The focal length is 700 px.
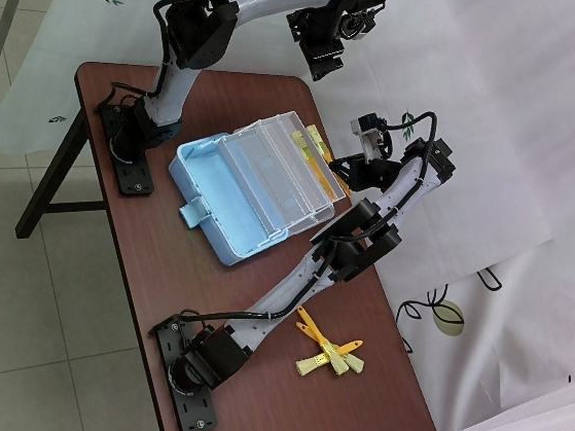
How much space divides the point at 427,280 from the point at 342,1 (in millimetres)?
637

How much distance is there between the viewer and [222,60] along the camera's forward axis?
1.571 m

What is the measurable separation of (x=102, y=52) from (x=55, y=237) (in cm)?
77.9

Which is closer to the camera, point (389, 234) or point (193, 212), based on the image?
point (389, 234)

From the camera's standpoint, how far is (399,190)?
1.167 meters

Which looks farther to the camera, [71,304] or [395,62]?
[71,304]

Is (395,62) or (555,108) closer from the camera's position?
(555,108)

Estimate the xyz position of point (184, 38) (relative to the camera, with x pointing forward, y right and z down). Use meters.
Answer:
(1.053, -0.156, -0.268)

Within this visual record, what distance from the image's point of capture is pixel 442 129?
1425mm

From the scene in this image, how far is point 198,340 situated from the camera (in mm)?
1147

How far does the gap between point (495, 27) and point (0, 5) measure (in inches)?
66.07

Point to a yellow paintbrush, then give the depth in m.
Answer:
[296, 135], 1.503 m

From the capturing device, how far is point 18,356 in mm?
1818

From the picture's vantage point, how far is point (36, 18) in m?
2.325

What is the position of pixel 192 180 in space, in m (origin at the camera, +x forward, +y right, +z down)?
(1.361, -0.185, -0.068)

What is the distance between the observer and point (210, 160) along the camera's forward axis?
1487 millimetres

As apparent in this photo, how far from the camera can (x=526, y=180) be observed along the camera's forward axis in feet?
4.219

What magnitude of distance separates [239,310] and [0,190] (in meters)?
1.003
